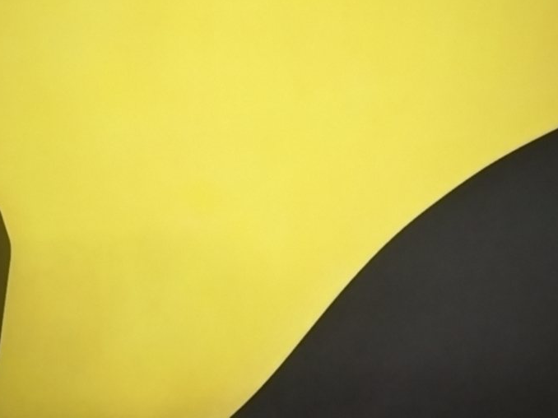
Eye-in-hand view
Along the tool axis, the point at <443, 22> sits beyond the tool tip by 4.3 cm.
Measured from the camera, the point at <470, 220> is 24.4 cm away.
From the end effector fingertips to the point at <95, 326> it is 7.2 cm.
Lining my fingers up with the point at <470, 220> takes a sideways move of 5.0 cm right.
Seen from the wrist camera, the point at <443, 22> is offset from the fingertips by 2.4 cm right.
